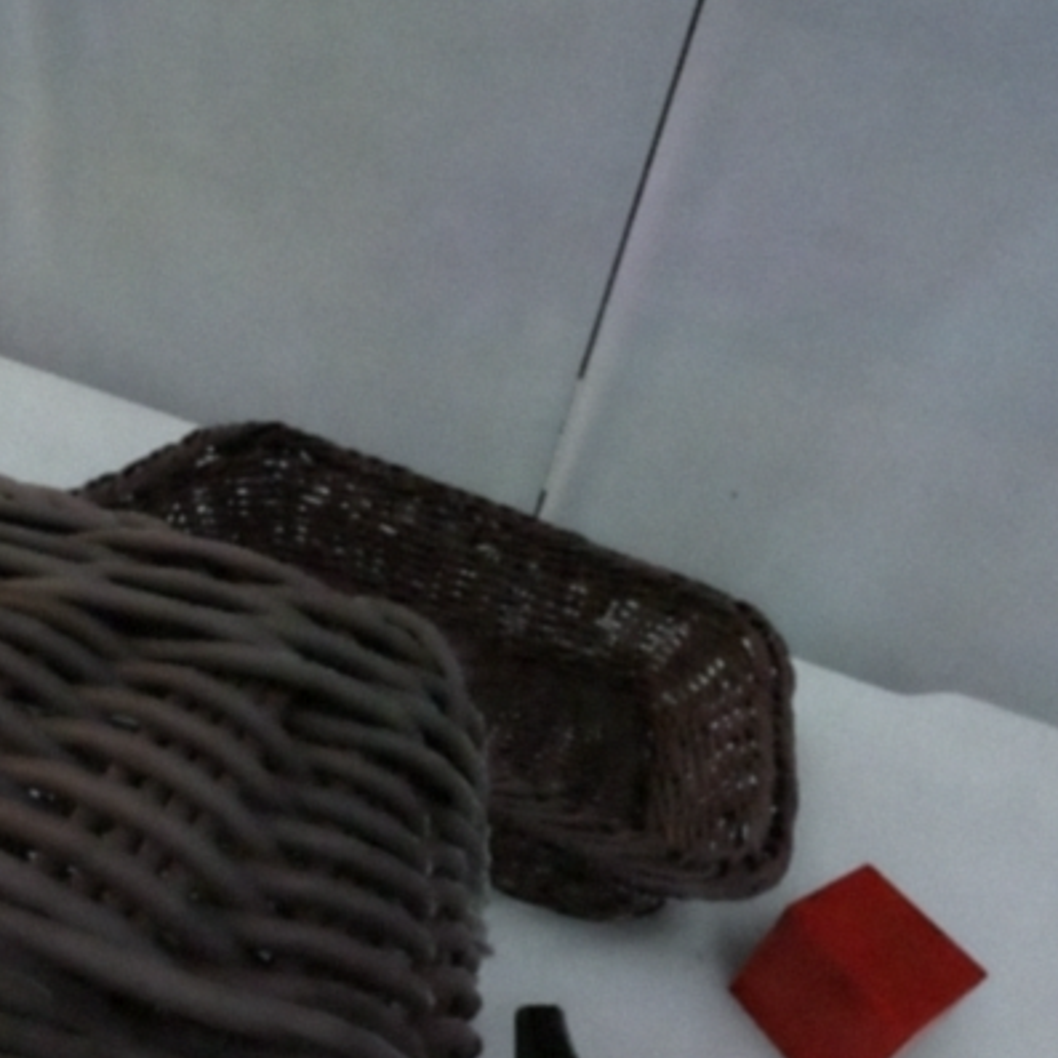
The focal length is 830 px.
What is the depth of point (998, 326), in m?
0.431
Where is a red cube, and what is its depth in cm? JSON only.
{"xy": [827, 1011], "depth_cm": 26.4}
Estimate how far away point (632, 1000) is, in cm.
28.5
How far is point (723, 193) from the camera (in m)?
0.432
